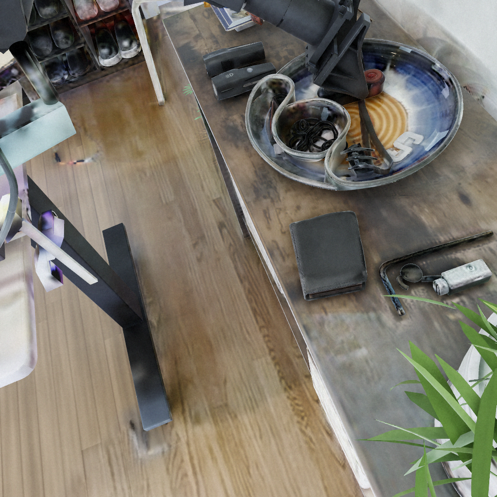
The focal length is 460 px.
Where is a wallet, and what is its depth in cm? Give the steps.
Location: (327, 264)
Endpoints: (296, 261), (362, 248)
Size in pixels = √((362 − 296)² + (261 − 248)²) = 67 px
Actual size ≈ 7.8 cm
Depth = focal length × actual size ÷ size in pixels = 460 × 7.8 ÷ 67 = 53.6 cm
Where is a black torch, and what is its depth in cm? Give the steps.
Location: (218, 64)
Endpoints: (205, 66), (263, 48)
Size in pixels = √((263 − 205)² + (66 − 48)²) = 61 px
Actual size ≈ 10.1 cm
Depth = focal length × actual size ÷ size in pixels = 460 × 10.1 ÷ 61 = 76.2 cm
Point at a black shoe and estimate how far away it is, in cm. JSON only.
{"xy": [124, 39], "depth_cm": 207.5}
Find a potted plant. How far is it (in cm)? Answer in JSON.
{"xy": [475, 434], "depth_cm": 15.6}
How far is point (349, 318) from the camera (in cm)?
51.4
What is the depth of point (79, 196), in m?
1.753
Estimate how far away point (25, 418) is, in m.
1.324
